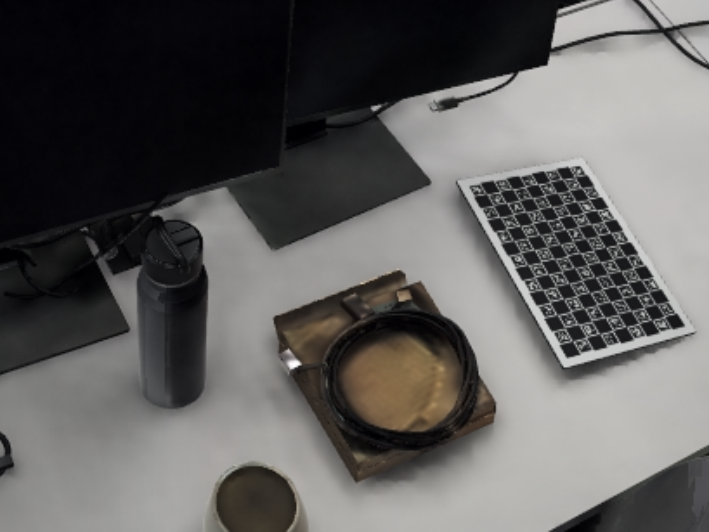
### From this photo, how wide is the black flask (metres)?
0.07 m

